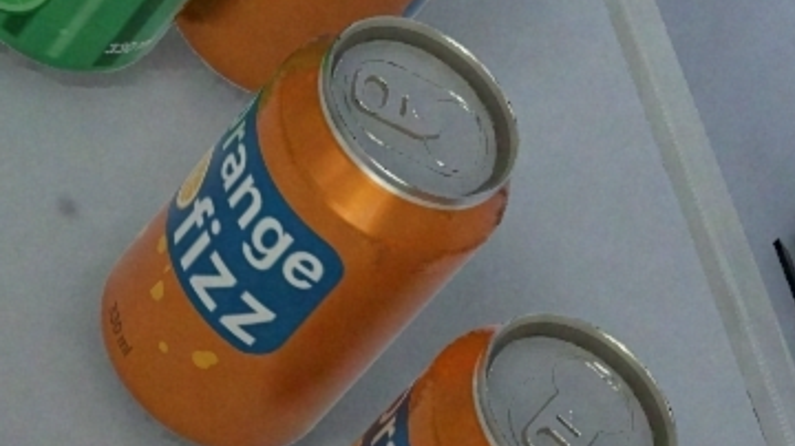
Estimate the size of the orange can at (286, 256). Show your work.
Actual size ≈ 12.2 cm
Edge pixels: (144, 410), (474, 55)
Size in pixels = √((474 − 144)² + (410 − 55)²) = 485 px
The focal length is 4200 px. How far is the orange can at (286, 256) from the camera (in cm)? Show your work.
Depth = focal length × actual size ÷ size in pixels = 4200 × 12.2 ÷ 485 = 105.6 cm
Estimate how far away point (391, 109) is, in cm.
100.9
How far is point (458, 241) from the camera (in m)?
1.01
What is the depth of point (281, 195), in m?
1.00
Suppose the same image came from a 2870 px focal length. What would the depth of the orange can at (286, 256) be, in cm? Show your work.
Depth = focal length × actual size ÷ size in pixels = 2870 × 12.2 ÷ 485 = 72.2 cm
